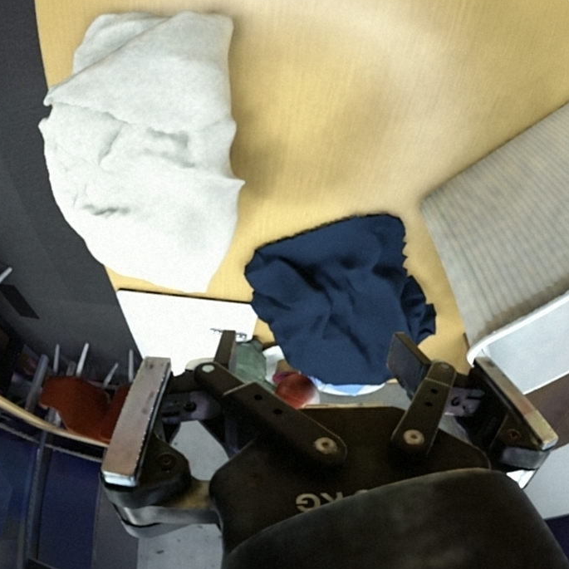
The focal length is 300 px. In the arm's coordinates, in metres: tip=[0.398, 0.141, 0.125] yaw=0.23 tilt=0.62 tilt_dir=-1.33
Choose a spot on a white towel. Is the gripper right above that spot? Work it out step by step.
White towel: pixel (125, 170)
Where the gripper would land: (297, 189)
Gap right in the picture ≈ -0.122 m
Gap up in the picture ≈ 0.061 m
Picture right, in the arm's axes = (cos(yaw), sin(yaw)) = (cos(0.23), sin(0.23)) = (0.974, 0.228)
Picture up, in the arm's axes = (-sin(yaw), cos(yaw)) = (-0.228, 0.974)
Move = gap right × picture right + gap up × picture up = -0.122 × (0.974, 0.228) + 0.061 × (-0.228, 0.974) = (-0.133, 0.032) m
New position = tip + move = (0.398, 0.141) + (-0.133, 0.032) = (0.265, 0.173) m
Distance to move = √((-0.133)² + 0.032²) = 0.137 m
Lined up (within 0.02 m)? 0.137 ≥ 0.02, so no
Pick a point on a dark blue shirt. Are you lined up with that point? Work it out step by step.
Dark blue shirt: pixel (350, 323)
Where the gripper would land: (297, 189)
Gap right in the picture ≈ 0.081 m
Gap up in the picture ≈ -0.155 m
Picture right, in the arm's axes = (cos(yaw), sin(yaw)) = (cos(0.23), sin(0.23)) = (0.974, 0.228)
Picture up, in the arm's axes = (-sin(yaw), cos(yaw)) = (-0.228, 0.974)
Move = gap right × picture right + gap up × picture up = 0.081 × (0.974, 0.228) + (-0.155) × (-0.228, 0.974) = (0.114, -0.133) m
New position = tip + move = (0.398, 0.141) + (0.114, -0.133) = (0.512, 0.008) m
Distance to move = √(0.114² + (-0.133)²) = 0.175 m
Lined up (within 0.02 m)? 0.175 ≥ 0.02, so no
